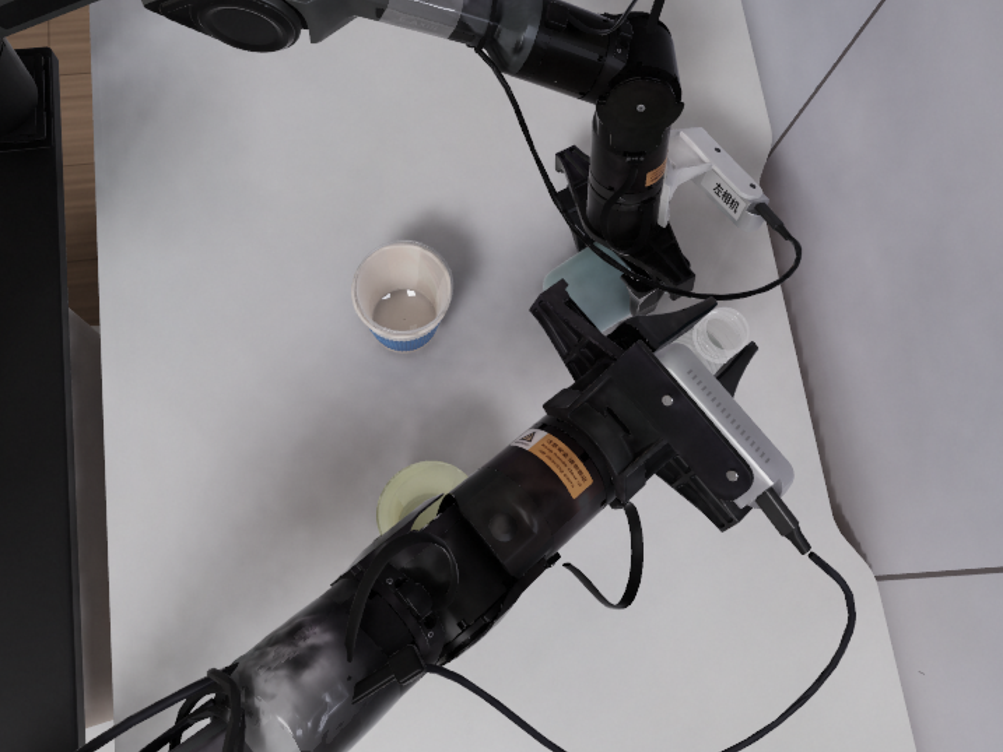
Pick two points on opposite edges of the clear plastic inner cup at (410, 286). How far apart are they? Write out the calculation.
True size ≈ 7.6 cm
Edges: (354, 286), (452, 286)
Size in pixels = 452 - 354 = 98 px
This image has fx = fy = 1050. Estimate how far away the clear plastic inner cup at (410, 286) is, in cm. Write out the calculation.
Depth = focal length × true size / size in pixels = 1050 × 7.6 / 98 = 81.4 cm
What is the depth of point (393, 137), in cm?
94.8
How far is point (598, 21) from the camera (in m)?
0.678
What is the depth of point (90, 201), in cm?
165.2
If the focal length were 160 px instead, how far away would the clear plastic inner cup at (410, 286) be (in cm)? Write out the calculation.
Depth = focal length × true size / size in pixels = 160 × 7.6 / 98 = 12.4 cm
